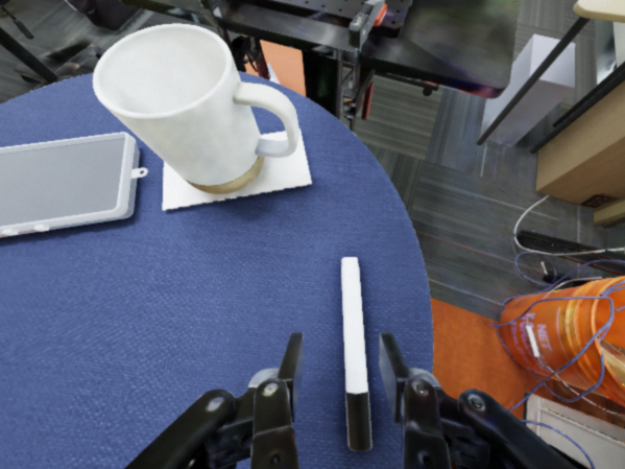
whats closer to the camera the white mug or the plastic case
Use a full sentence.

Measured from the camera, the closer of the white mug and the plastic case is the white mug.

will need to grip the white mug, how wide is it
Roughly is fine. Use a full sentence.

A gripper closing on the white mug needs an opening of about 8 cm.

